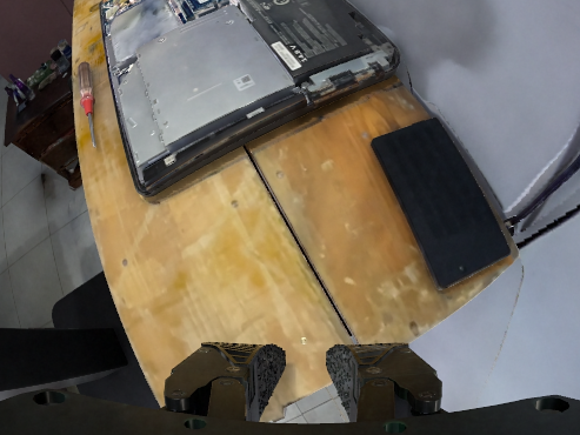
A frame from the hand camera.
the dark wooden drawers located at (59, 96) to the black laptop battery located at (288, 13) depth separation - 72.8 centimeters.
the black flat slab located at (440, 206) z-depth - 18.9 centimeters.
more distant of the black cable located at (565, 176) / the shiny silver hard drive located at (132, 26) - The shiny silver hard drive.
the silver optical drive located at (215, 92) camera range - 21.0 centimeters.
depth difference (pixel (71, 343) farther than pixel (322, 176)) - 48.7 centimeters.
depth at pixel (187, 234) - 20.4 centimeters.
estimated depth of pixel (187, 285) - 19.4 centimeters.
